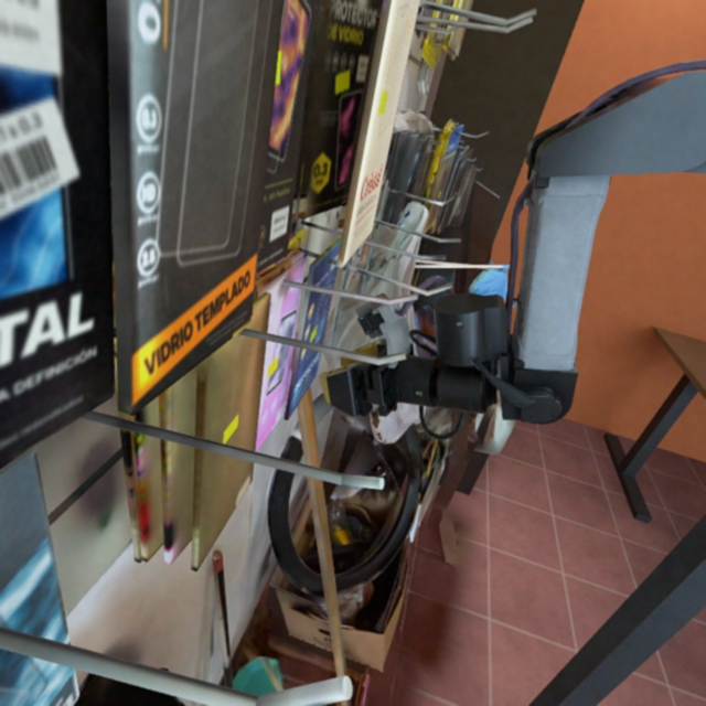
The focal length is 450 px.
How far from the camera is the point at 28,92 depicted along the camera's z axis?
8.9 cm

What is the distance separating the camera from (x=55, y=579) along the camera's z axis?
188mm

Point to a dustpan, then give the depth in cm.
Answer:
(263,673), 123.7 cm

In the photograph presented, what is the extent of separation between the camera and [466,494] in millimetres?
2083

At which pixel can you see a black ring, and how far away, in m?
(355, 583), 1.172 m

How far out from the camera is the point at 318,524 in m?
0.75

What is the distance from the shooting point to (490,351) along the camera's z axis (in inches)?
17.75

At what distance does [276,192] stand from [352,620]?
131.2cm

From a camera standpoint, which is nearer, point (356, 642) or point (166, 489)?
point (166, 489)

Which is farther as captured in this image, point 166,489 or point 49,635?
point 166,489

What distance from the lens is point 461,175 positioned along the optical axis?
39.31 inches

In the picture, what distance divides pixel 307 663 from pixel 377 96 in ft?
5.10

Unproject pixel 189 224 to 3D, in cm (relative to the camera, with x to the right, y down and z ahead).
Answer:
(-5.1, -4.0, 14.0)

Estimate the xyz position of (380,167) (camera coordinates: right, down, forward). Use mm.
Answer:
(20, -137, 328)

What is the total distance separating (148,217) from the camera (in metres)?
0.12

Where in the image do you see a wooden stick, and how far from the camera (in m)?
[317, 489], 0.709 m

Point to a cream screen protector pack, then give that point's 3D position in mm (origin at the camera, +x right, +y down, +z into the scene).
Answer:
(377, 127), at (16, -143, 282)

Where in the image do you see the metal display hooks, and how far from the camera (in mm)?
(296, 697), 102 mm

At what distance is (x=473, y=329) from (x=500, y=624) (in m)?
1.57

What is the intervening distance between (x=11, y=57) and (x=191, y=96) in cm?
4.6

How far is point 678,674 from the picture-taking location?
1.56 metres

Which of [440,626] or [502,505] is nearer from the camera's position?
[440,626]
